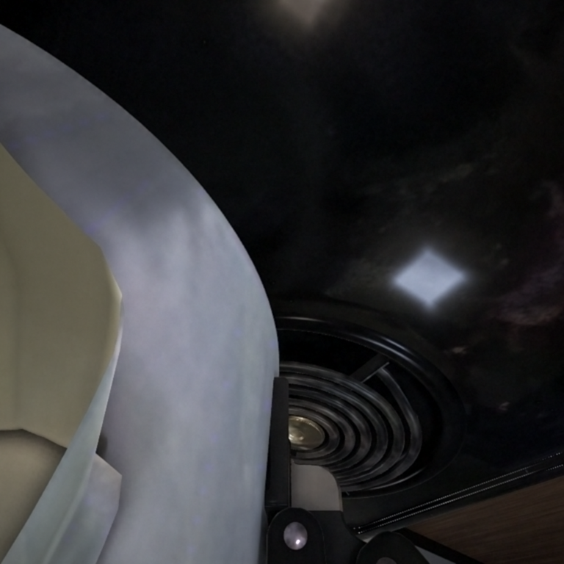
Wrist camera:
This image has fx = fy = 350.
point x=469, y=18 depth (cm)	11.8
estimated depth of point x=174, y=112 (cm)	15.1
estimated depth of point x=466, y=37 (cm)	12.1
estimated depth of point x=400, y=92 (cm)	13.3
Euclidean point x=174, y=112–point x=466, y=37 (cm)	11.4
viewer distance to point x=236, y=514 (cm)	6.3
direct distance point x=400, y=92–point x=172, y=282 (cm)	11.8
